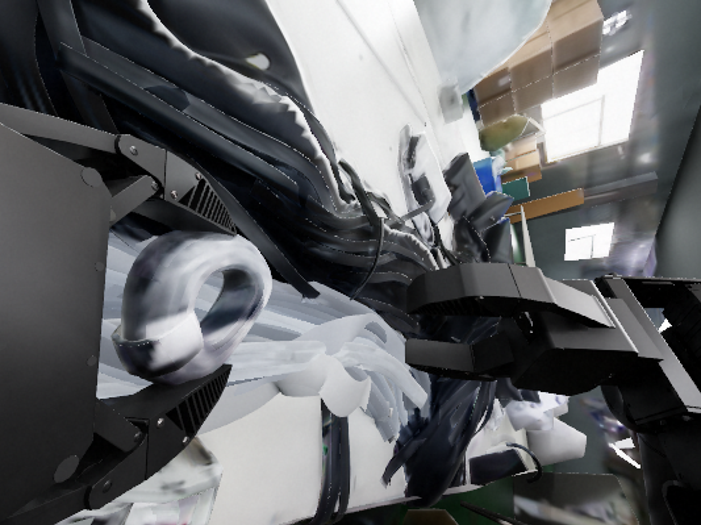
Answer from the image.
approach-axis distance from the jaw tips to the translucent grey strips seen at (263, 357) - 0.123m.
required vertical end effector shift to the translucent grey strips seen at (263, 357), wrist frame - Down 0.075m.
